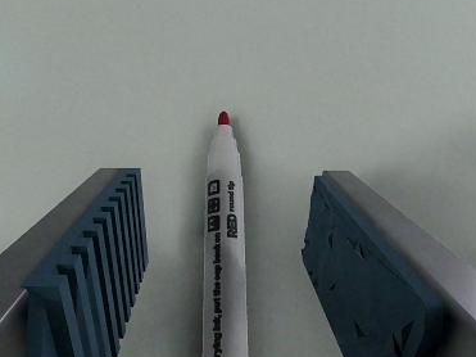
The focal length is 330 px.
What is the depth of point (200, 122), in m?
0.124
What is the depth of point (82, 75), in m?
0.131
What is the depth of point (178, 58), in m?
0.134
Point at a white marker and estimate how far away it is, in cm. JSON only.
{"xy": [229, 275], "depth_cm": 9.2}
